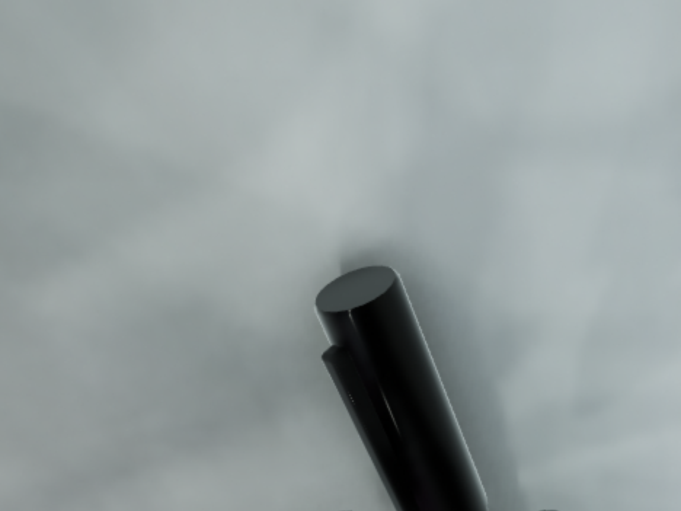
Under 20 centimetres from the camera, the surface at x=387, y=339?
Answer:
Yes
Tell me how far into the scene the surface at x=395, y=482 sits, measured from the camera.
Answer:
Maybe 8.7 centimetres.
The surface at x=395, y=482 to the surface at x=408, y=494, how far?
Answer:
Approximately 0.4 centimetres.
How far is the surface at x=447, y=422 from where the picture was taken?
Answer:
Maybe 8.7 centimetres.
So how far away from us is the surface at x=409, y=366 in this picture?
Answer:
That's 8.2 centimetres.
